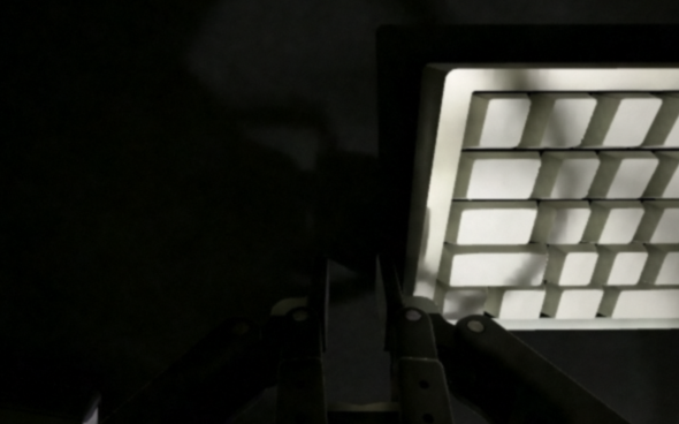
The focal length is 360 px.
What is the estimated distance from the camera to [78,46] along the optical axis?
131 millimetres

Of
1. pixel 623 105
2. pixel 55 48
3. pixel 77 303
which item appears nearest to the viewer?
pixel 623 105

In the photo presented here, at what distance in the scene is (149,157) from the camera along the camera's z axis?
0.148m

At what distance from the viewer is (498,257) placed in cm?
13.7

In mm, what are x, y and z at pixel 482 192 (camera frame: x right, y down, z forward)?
(48, -6, 122)

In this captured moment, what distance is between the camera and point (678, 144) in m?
0.113

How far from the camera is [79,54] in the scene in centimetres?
13.2

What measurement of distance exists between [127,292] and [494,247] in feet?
0.553

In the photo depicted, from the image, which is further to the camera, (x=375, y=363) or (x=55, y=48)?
(x=375, y=363)

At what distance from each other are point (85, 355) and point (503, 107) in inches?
9.01

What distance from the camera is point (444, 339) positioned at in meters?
0.114

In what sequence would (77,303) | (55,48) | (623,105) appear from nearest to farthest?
(623,105) → (55,48) → (77,303)

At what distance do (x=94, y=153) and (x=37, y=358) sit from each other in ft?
0.421

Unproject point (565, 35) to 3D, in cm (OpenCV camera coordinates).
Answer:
(8.1, -6.3, 13.1)

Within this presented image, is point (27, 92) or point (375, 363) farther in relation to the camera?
point (375, 363)

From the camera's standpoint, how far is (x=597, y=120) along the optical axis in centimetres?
11.2

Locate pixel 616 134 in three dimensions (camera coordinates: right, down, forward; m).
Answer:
(0.084, -0.024, 0.110)

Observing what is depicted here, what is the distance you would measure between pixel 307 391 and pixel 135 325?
0.138m

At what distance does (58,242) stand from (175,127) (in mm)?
81

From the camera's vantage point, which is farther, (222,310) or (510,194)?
(222,310)

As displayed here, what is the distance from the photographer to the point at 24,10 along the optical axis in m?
0.126

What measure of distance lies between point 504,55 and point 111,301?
0.205 meters

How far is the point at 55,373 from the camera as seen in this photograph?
0.651 feet
